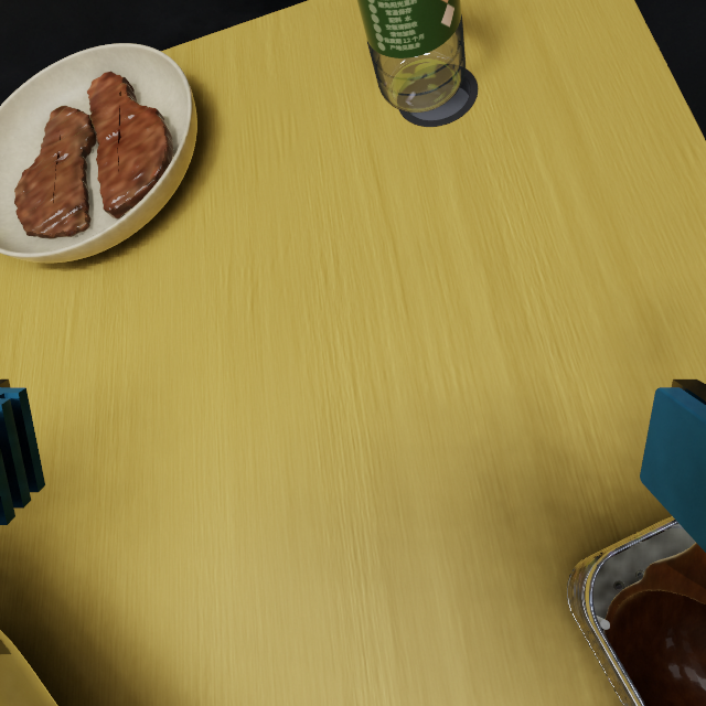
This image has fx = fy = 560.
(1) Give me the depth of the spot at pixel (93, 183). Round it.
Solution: The spot at pixel (93, 183) sits about 46 cm away.
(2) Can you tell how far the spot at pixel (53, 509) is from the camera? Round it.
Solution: 37 cm.
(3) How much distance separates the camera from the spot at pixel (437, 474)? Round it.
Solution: Roughly 31 cm from the viewpoint.
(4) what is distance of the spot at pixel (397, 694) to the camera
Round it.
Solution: About 28 cm from the camera.
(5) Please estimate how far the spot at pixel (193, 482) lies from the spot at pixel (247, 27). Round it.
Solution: Roughly 40 cm.
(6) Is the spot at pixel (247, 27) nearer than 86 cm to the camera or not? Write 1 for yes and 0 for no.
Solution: 1
